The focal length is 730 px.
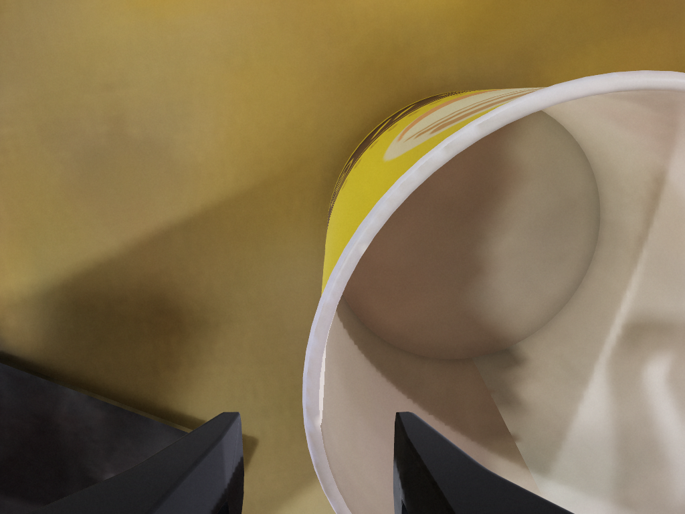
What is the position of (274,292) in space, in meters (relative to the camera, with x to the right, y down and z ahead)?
(-0.021, 0.011, 0.231)

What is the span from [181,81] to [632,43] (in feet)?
0.44

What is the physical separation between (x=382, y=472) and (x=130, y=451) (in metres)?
0.10

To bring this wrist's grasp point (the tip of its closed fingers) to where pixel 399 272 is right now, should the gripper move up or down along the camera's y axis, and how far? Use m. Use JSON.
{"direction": "up", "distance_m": 0.026}

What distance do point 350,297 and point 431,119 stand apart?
79mm

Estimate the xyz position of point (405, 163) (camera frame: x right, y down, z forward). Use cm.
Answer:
(1.2, -1.8, 14.0)

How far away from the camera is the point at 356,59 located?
210mm

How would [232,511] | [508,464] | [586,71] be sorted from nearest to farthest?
1. [232,511]
2. [508,464]
3. [586,71]

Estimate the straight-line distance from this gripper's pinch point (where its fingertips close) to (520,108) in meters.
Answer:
0.06

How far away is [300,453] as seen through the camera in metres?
0.25

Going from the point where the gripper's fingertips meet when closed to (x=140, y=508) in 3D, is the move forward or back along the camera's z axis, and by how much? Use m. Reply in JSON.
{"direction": "back", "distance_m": 0.049}

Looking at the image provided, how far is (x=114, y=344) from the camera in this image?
9.04 inches

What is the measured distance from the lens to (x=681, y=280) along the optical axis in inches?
7.65

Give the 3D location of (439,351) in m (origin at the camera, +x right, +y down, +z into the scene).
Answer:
(0.031, 0.031, 0.237)

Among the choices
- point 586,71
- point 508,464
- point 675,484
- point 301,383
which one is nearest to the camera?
point 675,484

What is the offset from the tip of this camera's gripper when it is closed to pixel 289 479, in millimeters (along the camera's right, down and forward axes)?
(-15, 47, 139)

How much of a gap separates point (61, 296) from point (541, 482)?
0.15 m

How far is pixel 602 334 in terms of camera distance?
8.58 inches

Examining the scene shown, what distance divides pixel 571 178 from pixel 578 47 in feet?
0.13

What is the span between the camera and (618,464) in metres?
0.19

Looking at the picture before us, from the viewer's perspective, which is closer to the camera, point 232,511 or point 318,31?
point 232,511

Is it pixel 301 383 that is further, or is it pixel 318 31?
pixel 301 383

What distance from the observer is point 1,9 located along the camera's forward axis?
0.19 metres

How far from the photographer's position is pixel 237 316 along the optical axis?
0.23 m

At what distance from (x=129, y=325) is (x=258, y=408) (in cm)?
5.1

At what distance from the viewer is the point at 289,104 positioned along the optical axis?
212mm

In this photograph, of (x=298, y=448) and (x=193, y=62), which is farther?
(x=298, y=448)
